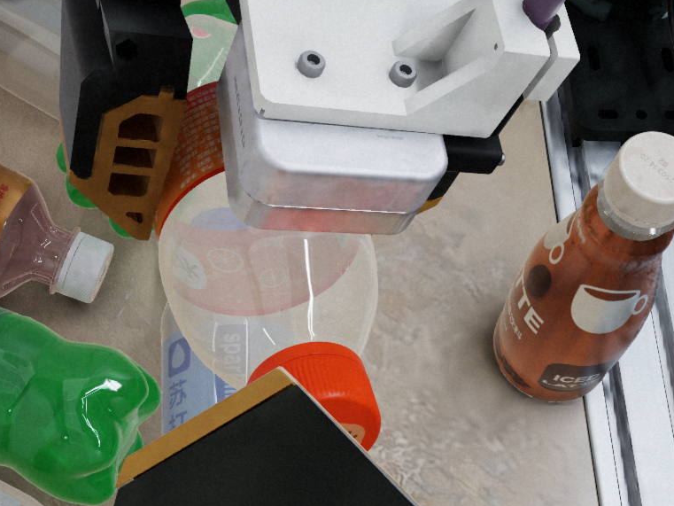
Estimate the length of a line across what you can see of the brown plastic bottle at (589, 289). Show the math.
Real span ≈ 5.4 cm
Endpoints: (529, 253), (644, 322)
Span in the image = √((644 - 529)² + (322 - 253)²) = 134 px
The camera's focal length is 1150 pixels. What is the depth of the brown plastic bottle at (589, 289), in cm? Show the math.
Depth = focal length · real span / span in the image = 1150 · 5.4 / 134 = 46.3 cm
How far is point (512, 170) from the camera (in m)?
0.591
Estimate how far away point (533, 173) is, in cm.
59.2
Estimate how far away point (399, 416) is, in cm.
52.4
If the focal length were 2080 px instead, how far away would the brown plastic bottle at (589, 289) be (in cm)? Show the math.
Depth = focal length · real span / span in the image = 2080 · 5.4 / 134 = 83.8 cm
